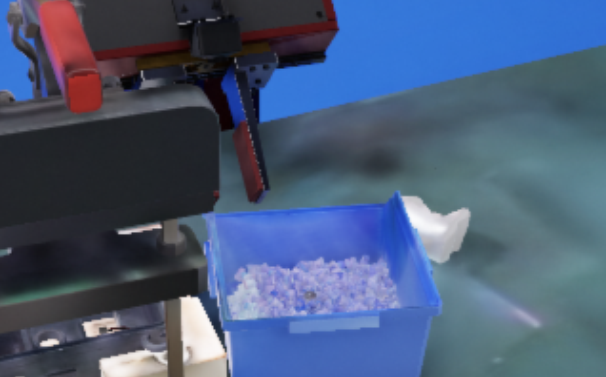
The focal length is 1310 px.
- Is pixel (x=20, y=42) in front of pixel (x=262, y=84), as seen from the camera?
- Yes
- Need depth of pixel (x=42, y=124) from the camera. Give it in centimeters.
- Roughly 53.1 cm
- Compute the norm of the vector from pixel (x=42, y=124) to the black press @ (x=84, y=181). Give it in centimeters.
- Roughly 3.3 cm
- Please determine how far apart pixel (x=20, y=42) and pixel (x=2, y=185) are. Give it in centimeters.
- Roughly 7.3 cm
